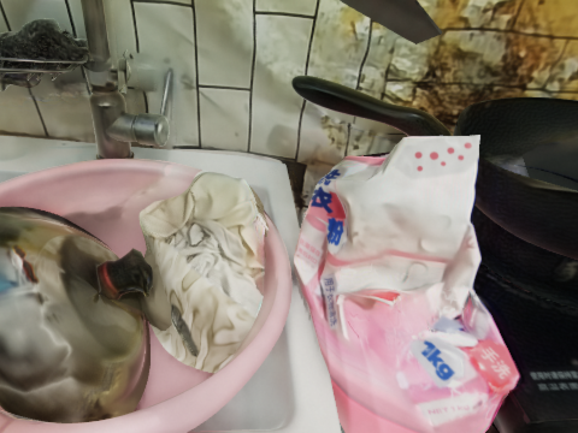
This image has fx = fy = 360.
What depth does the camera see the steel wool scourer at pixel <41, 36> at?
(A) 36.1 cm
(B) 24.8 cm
A
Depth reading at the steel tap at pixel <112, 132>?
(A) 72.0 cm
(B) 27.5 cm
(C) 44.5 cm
C
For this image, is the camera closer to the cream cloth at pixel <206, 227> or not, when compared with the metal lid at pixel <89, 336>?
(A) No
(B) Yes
A
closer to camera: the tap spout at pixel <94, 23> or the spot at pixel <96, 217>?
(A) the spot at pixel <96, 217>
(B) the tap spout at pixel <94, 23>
B
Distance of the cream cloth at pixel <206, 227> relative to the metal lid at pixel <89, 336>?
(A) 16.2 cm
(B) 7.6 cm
A
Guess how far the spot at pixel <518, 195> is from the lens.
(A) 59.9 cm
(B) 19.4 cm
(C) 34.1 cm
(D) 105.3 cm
C
